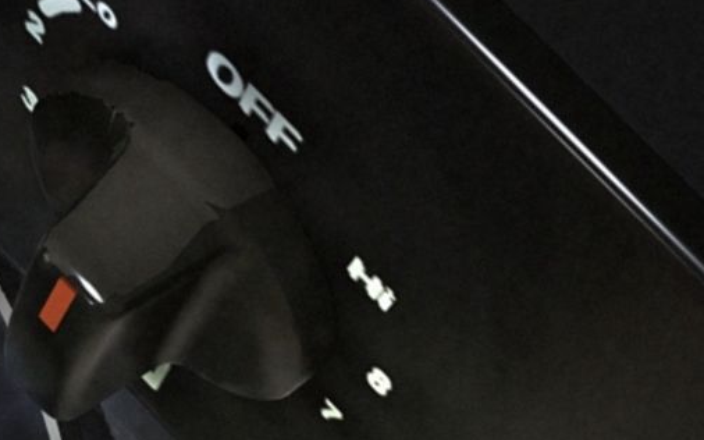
Q1. What distance is point 654,88 from the camera at in millimetres?
A1. 144 millimetres

Q2. What distance is point 267,405 from the camera at in millimetres?
A2. 227 millimetres

Q3. What distance is the stove knob located at 241,290 from the camera at in millimetres?
A3. 188 millimetres

Q4. What distance is point 166,174 from the camera at in millimetres?
A4. 181 millimetres

Q5. What distance is point 349,266 from the camera at in millimetres?
A5. 184 millimetres

